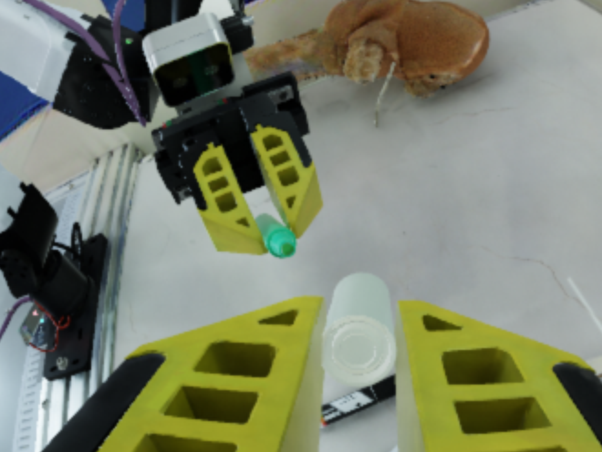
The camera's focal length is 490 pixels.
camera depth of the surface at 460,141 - 19 inches.
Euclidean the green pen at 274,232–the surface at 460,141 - 13 inches.
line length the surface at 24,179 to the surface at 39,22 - 23 inches.
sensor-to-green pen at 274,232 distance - 10 inches.
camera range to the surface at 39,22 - 12 inches.
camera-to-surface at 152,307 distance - 20 inches.
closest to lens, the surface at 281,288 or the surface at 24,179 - The surface at 281,288.
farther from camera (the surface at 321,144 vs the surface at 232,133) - The surface at 321,144.
